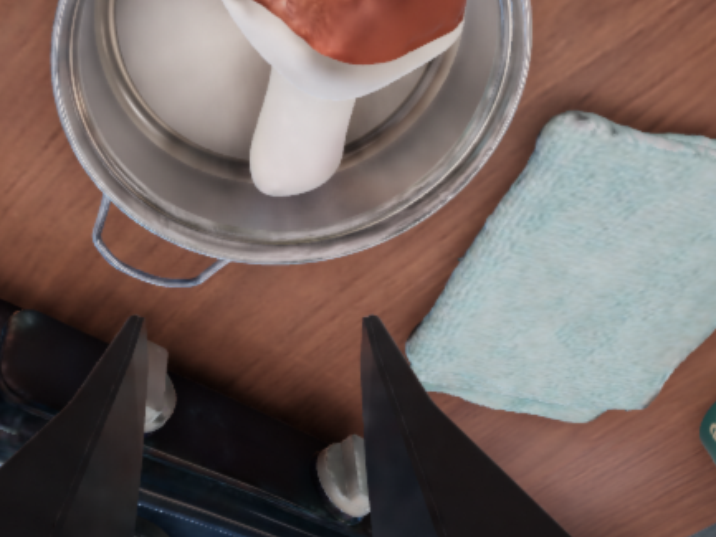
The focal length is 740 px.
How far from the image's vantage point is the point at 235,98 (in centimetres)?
18.5

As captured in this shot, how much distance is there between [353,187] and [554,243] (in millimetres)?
68

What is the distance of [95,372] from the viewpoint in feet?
0.388

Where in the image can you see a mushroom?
[354,4]

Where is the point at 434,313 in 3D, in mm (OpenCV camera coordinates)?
(23, 13, 247)

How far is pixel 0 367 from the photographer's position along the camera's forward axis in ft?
0.644

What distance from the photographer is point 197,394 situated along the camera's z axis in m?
0.250

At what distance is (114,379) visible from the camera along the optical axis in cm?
11.7

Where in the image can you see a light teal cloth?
[624,228]

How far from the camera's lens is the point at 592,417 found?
0.995 feet

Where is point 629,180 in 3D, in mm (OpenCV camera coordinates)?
(74, -25, 217)

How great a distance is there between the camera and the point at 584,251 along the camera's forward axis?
0.232m

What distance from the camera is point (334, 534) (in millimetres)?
268
